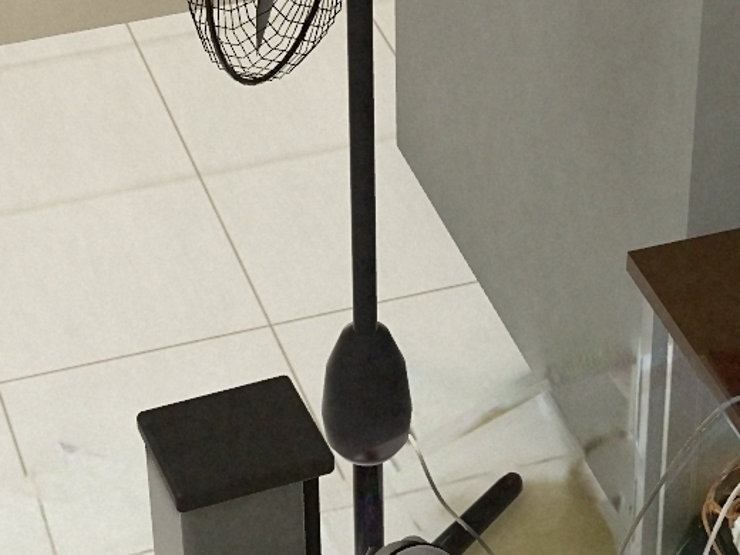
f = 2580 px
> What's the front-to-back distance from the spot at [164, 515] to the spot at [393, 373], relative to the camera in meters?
1.19
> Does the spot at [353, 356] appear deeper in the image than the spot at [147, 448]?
Yes.
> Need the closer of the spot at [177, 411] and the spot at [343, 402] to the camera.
spot at [177, 411]
